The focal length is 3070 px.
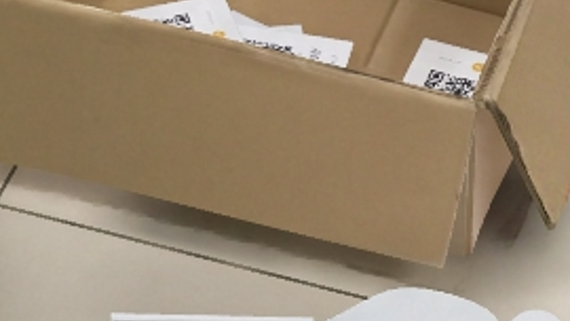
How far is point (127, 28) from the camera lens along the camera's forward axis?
7.895 feet

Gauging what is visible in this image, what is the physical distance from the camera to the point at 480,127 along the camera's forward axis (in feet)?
7.829

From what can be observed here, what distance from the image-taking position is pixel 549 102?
2.431m

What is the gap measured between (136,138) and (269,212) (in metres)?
0.121

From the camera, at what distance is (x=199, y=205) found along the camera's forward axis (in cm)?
244.5

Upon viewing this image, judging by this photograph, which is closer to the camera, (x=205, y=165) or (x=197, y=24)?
(x=205, y=165)

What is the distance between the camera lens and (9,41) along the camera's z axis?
243.8 centimetres

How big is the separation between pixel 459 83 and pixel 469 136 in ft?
0.825

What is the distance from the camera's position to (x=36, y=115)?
2.456 m

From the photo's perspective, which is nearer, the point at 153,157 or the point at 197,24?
the point at 153,157

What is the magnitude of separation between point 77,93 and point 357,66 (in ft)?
0.948

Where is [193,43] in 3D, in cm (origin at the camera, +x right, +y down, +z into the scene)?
(-7.2, -9.1, 239.6)

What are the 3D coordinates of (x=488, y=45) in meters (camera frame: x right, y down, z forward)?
(0.175, -0.099, 2.638)

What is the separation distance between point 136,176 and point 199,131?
0.070 m

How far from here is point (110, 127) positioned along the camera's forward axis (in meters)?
2.442

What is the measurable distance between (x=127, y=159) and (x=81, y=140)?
4.1 centimetres

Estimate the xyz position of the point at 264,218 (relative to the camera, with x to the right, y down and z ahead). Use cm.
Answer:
(-1.6, 4.6, 243.1)

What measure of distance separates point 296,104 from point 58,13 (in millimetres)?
204

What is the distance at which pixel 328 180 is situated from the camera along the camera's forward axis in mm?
2402

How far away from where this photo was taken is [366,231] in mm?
2409
